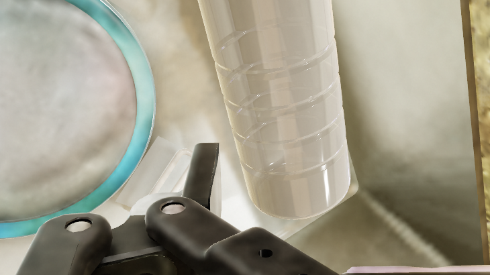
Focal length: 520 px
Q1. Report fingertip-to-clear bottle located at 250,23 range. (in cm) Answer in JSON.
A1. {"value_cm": 10.8}

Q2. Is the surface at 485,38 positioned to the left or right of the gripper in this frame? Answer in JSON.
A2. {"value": "right"}

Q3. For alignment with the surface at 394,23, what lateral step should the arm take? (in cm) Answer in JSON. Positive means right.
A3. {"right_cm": 3.2}

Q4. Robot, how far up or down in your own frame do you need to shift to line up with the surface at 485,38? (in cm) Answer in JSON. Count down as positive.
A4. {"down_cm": -2.7}

